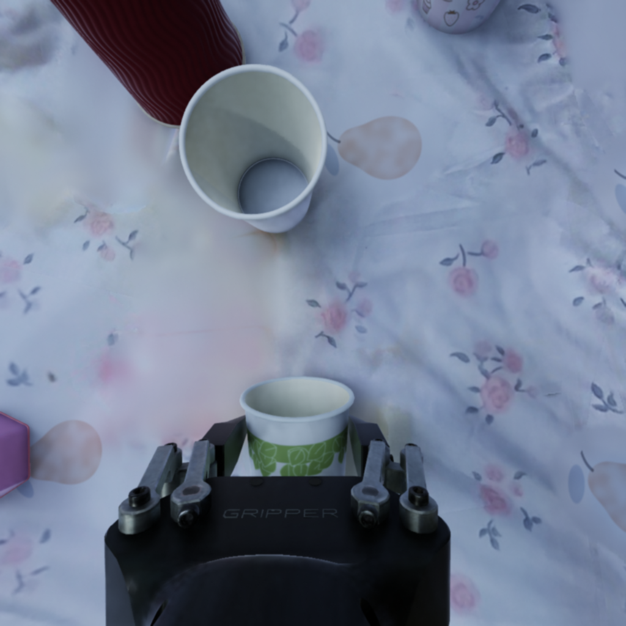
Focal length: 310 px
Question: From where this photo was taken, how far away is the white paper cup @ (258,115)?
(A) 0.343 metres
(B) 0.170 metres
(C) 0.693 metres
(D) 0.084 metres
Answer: (B)

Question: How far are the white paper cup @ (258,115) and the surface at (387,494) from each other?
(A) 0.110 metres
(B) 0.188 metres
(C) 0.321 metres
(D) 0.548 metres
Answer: (B)

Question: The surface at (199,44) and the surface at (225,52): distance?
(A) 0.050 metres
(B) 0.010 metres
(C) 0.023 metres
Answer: (C)

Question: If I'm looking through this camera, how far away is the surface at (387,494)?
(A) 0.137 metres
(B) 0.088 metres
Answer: (B)

